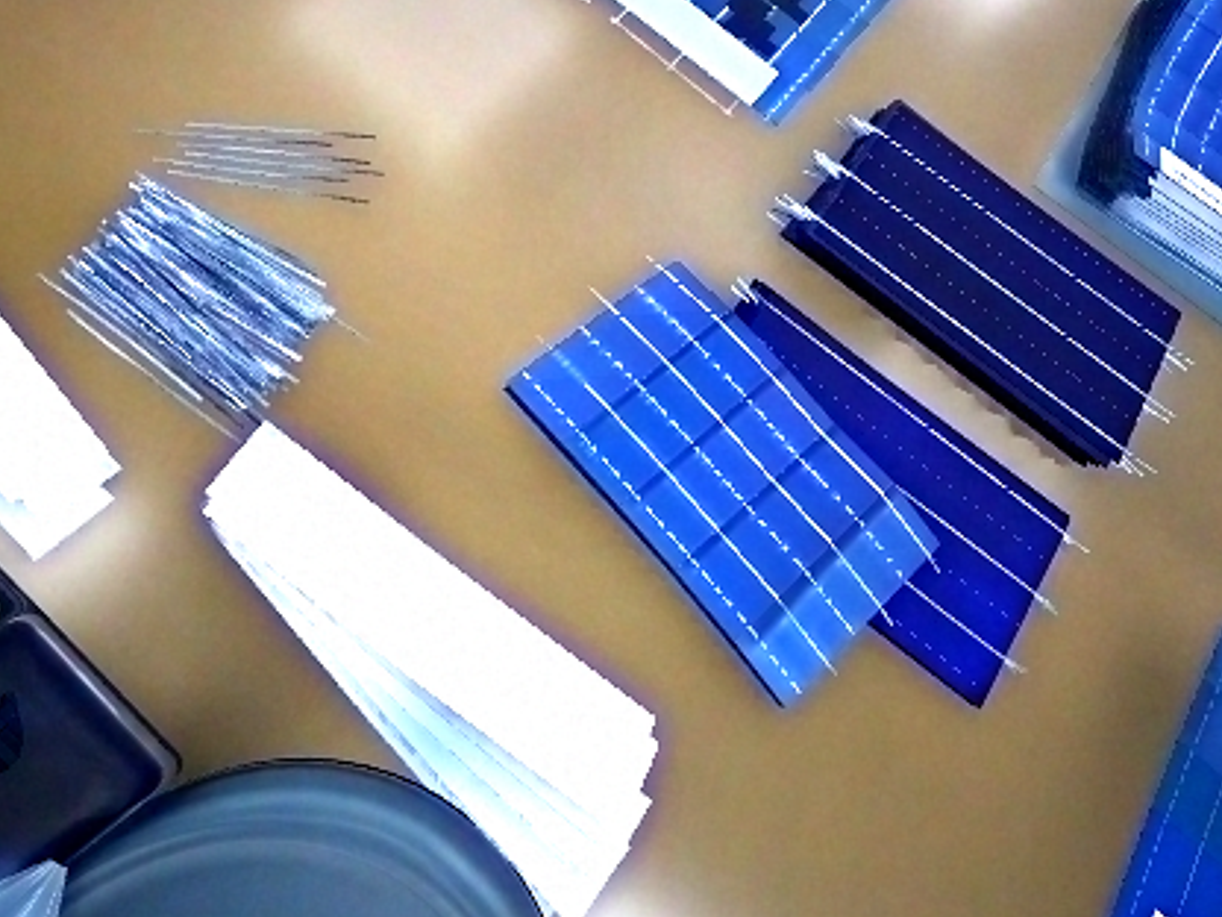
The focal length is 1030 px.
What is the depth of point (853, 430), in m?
0.453
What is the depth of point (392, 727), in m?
0.363
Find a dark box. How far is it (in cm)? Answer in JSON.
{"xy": [33, 706], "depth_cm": 30.6}
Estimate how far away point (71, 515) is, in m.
0.365
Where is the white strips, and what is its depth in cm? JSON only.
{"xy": [483, 686], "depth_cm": 35.9}
